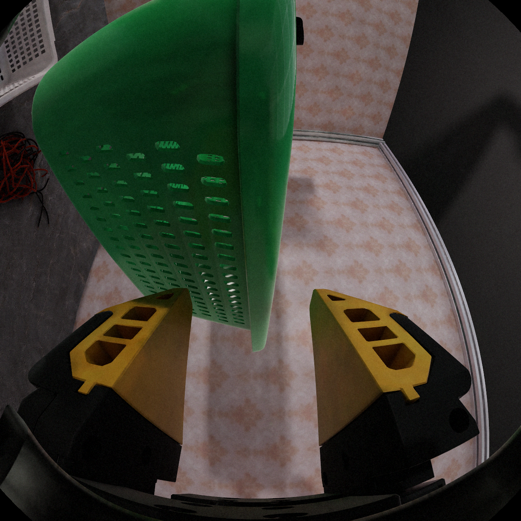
the point at (142, 225) left-right relation to gripper = left
the point at (246, 378) vs the point at (247, 325) gripper proximity = the point at (247, 325)
the point at (142, 225) along-axis offset from the fingertips = 0.6 centimeters
